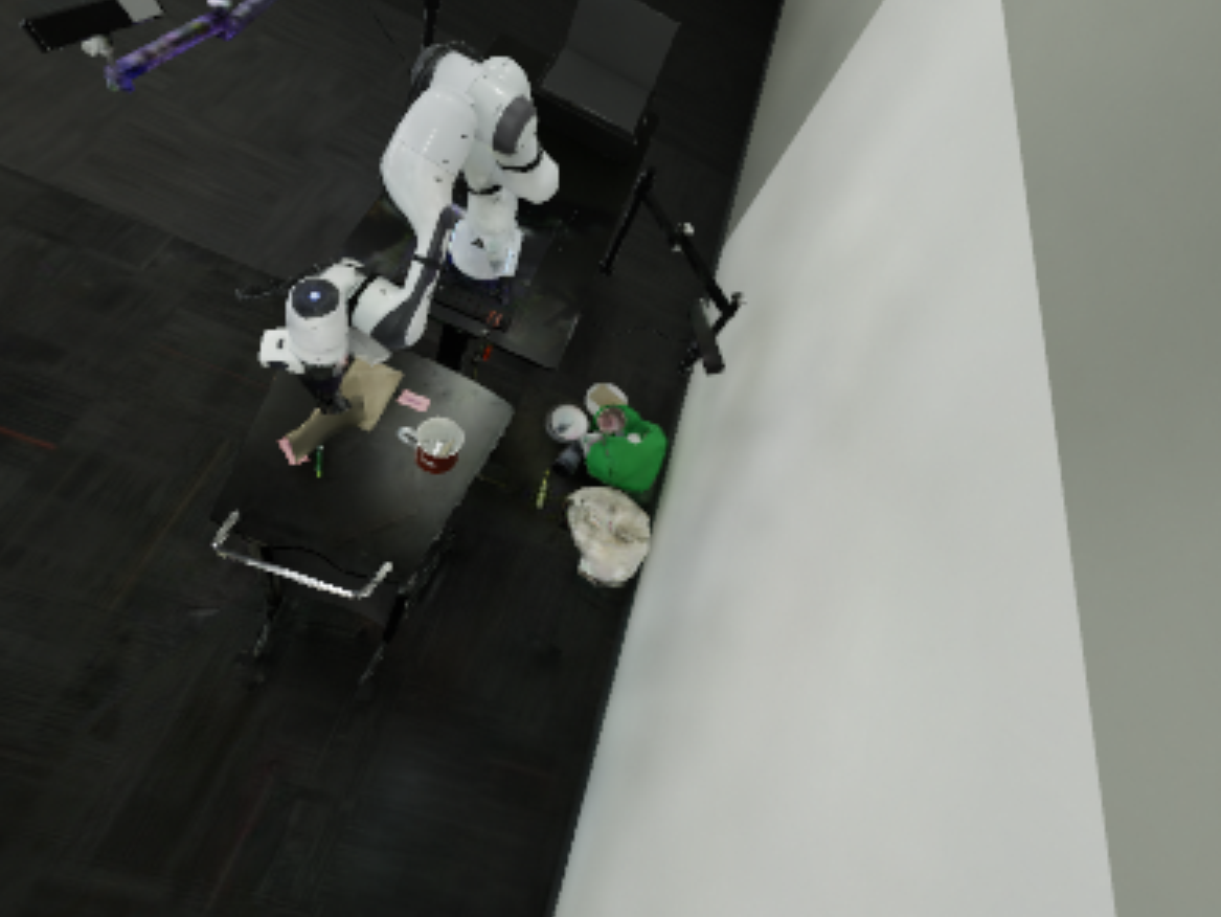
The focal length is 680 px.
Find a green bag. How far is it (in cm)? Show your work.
Location: (635, 450)
Opposite edges: (590, 429), (658, 468)
Size in pixels = sqrt((658 - 590)^2 + (468 - 429)^2) = 78 px
Real size: about 32.0 cm
Depth = focal length * real size / size in pixels = 680 * 32.0 / 78 = 279.0 cm
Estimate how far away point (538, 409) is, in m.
2.792
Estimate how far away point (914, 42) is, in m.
1.926
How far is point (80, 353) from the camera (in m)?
2.235
